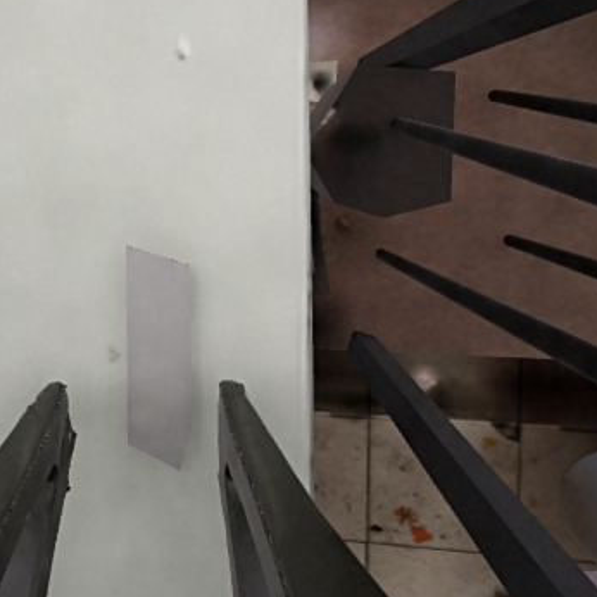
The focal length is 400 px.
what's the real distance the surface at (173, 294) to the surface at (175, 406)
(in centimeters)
2.8 centimeters

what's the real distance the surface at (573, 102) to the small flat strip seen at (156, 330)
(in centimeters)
61.5 centimeters

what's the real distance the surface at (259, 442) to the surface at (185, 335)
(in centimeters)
3.2 centimeters

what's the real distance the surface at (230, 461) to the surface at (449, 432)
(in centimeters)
60.9 centimeters

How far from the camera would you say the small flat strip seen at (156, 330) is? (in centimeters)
10.0 centimeters

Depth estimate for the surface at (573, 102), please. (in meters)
0.551 meters

